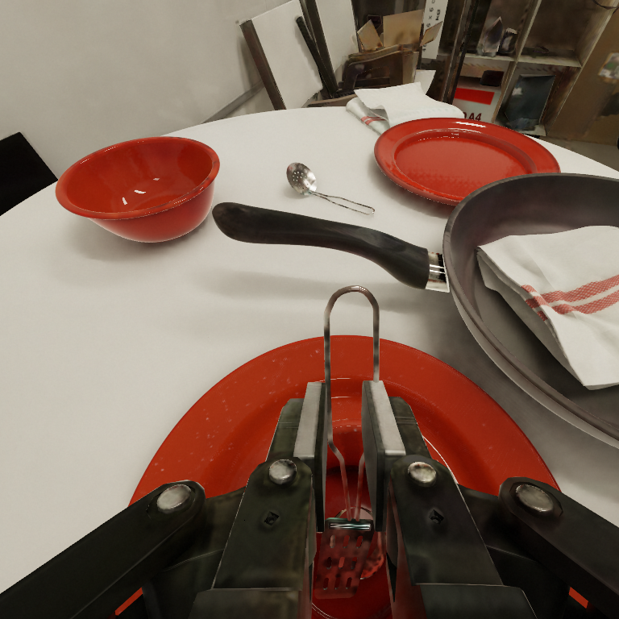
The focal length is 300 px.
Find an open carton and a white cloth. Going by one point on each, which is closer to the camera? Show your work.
Open carton: pixel (408, 29), depth ≈ 134.7 cm
White cloth: pixel (405, 101), depth ≈ 56.5 cm
Comparison: 56.5 < 134.7
Closer to the camera: white cloth
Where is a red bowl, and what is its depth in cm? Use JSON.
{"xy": [132, 198], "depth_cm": 38.2}
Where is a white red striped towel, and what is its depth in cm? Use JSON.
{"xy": [606, 275], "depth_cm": 26.6}
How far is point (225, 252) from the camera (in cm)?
33.9
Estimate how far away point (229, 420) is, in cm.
20.9
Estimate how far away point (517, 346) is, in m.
0.261
